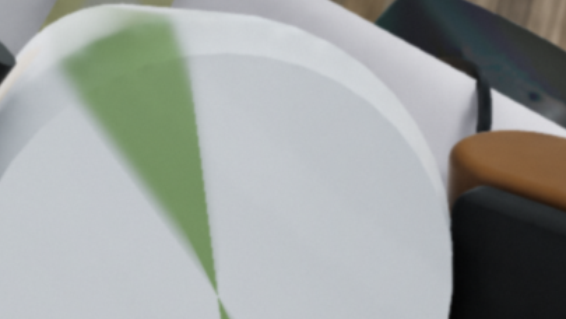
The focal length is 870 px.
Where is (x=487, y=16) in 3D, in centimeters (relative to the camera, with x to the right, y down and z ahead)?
(30.3, -21.3, 129.9)

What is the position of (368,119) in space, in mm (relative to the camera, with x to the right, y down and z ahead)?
(8, -4, 81)

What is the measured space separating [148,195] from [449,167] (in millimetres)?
34

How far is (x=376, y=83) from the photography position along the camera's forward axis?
0.086 meters

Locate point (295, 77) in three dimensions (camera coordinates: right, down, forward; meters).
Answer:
(0.001, -0.007, 0.078)

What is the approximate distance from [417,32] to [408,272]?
45.38 inches

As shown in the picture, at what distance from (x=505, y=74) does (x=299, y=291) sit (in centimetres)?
111.9

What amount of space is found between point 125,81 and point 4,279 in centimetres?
2.0

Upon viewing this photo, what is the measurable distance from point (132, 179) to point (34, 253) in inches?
0.42

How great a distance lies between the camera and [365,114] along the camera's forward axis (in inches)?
3.18

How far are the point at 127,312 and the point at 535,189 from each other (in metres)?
0.040

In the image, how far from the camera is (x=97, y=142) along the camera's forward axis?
75 mm

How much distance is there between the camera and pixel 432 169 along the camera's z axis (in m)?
0.087

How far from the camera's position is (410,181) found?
83 mm

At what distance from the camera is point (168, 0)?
34.0 centimetres

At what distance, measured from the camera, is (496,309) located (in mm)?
87

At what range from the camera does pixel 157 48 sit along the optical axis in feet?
0.251

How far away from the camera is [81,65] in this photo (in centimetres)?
7.7
